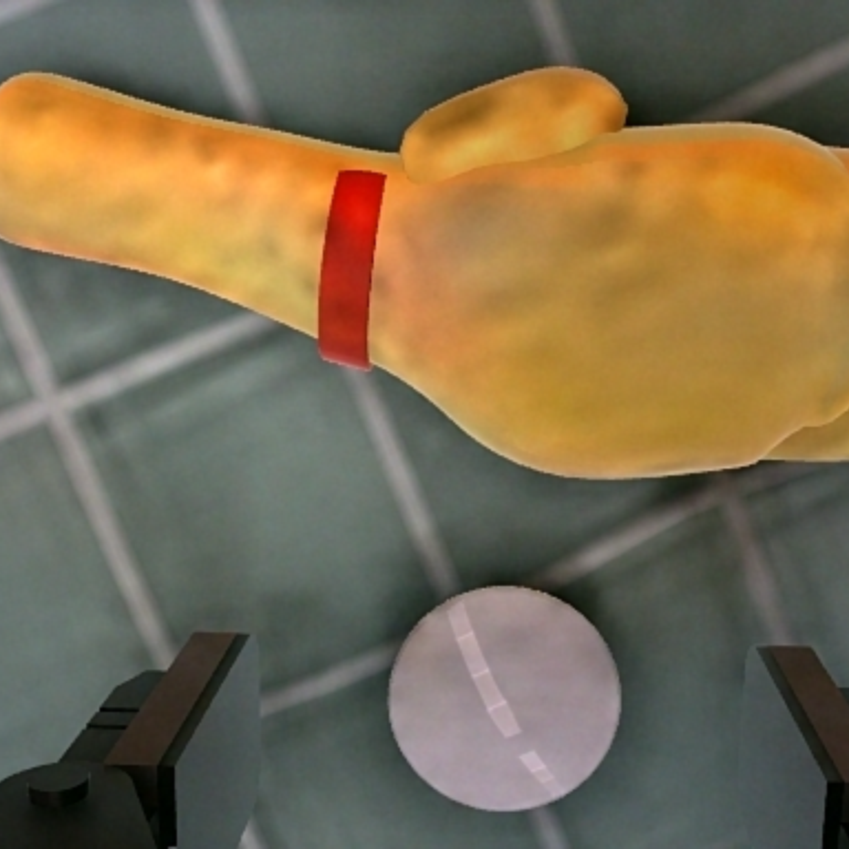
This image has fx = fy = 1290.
(1) For a straight-on approach to pixel (215, 29), what lateral and vertical repositioning does the gripper need first, in cm? No need to be exact.
Solution: Left: 4 centimeters, up: 8 centimeters.
(2) What's the fingertip-to-target distance if the target is pixel (359, 671), in cm? No need to be exact.
Solution: 3 centimeters.
(3) What depth would a depth sensor at the camera report for the white round disc, in cm? No need to be exact.
Solution: 16 centimeters.
